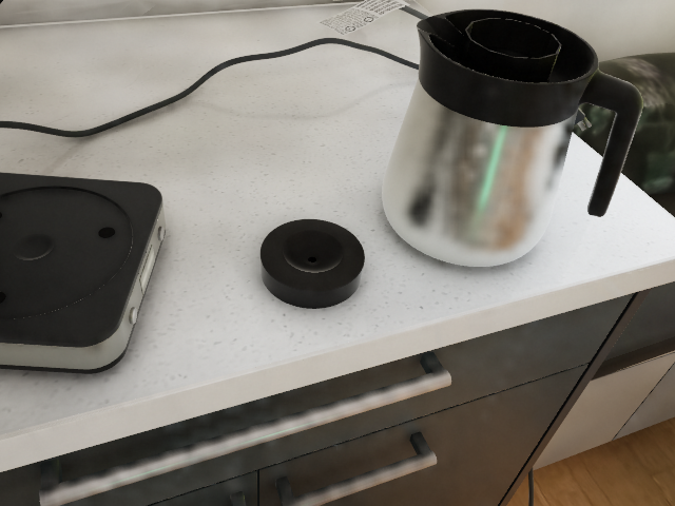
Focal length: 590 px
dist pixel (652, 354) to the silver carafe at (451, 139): 78 cm
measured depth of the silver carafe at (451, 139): 45 cm
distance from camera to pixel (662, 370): 115 cm
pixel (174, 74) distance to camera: 73 cm
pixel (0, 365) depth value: 40 cm
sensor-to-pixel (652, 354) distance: 103 cm
